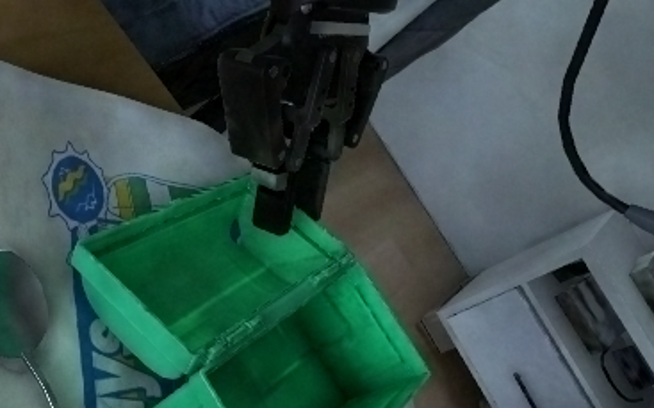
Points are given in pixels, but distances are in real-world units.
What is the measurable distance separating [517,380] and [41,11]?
188.5cm

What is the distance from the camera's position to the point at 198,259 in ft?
1.278

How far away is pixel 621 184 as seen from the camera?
2.179m

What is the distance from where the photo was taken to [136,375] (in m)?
0.332

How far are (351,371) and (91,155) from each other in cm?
19.3

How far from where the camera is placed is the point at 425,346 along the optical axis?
7.085ft

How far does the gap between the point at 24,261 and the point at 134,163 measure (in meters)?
0.103

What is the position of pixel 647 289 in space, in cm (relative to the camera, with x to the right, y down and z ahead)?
(85.9, 22.8, 194.2)

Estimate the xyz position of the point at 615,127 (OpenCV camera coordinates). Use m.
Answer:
(0.860, -0.232, 2.137)

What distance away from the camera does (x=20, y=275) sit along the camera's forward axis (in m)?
0.302

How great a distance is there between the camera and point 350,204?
2227mm

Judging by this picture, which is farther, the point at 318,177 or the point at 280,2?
the point at 318,177

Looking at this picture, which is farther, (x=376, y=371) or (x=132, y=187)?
(x=376, y=371)

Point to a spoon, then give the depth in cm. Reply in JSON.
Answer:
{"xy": [0, 321], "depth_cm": 29.4}

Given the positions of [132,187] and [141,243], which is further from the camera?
[132,187]

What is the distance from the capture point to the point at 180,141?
0.418m

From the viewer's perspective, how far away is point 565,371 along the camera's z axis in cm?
197.8

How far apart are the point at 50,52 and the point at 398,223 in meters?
2.025
